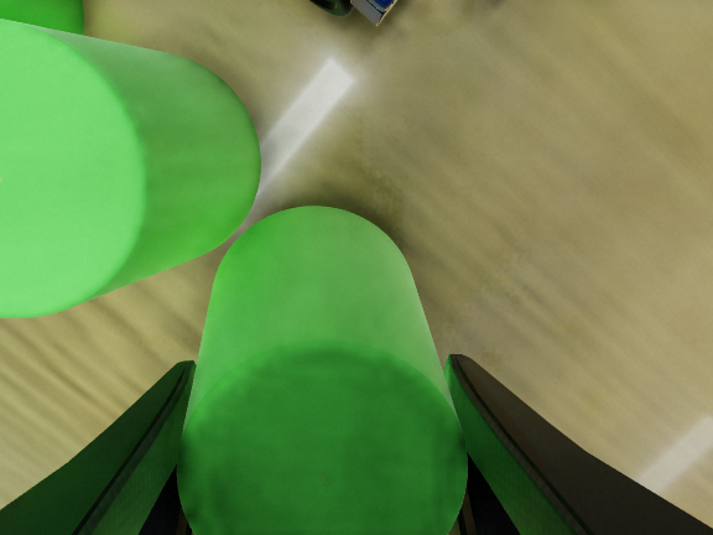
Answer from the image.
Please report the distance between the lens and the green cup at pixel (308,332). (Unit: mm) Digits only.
76

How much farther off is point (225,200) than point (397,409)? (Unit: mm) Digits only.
47

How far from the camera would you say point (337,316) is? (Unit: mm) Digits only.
82

